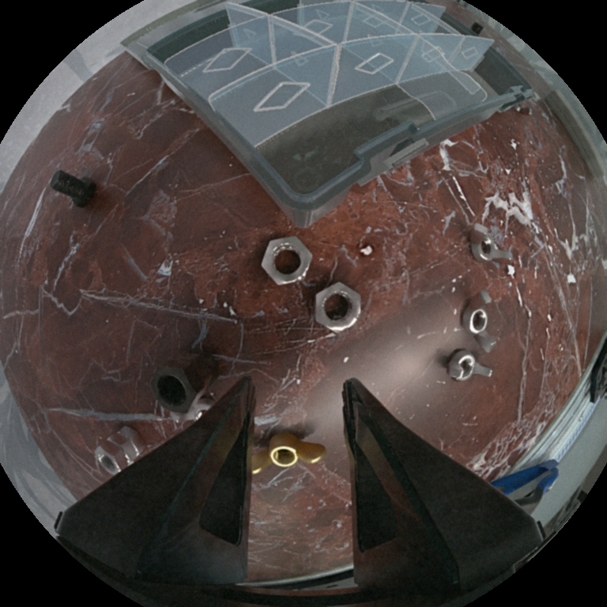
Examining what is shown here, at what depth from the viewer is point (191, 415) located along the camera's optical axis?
0.123 metres

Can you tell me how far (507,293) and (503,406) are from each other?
9.9cm

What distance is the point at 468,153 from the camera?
0.130 m

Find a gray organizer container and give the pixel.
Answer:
(402, 73)

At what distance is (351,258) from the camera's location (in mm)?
132

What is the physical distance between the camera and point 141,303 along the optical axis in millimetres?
130

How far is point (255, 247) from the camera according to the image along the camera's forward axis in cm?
13.0

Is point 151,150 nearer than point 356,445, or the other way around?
point 356,445

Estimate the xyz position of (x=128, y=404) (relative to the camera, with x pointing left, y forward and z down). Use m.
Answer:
(0.132, 0.132, 0.076)

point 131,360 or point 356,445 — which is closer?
point 356,445

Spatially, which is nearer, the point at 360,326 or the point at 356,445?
the point at 356,445

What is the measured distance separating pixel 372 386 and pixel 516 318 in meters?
0.136

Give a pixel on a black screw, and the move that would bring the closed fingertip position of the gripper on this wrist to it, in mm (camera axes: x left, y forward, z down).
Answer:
(84, 188), offset (172, 27, -125)

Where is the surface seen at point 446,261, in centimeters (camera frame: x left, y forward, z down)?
(-9.3, 13.3, -2.8)

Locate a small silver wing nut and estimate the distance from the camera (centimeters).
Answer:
[482,299], 11.6 centimeters

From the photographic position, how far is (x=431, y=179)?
131 mm

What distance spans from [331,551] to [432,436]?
0.543 ft

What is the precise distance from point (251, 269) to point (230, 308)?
0.083 feet

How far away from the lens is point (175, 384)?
10.8 cm

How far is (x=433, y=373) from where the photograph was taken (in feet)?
0.445

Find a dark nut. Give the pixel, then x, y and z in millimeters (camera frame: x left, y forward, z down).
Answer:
(191, 375), at (52, 97, 33)
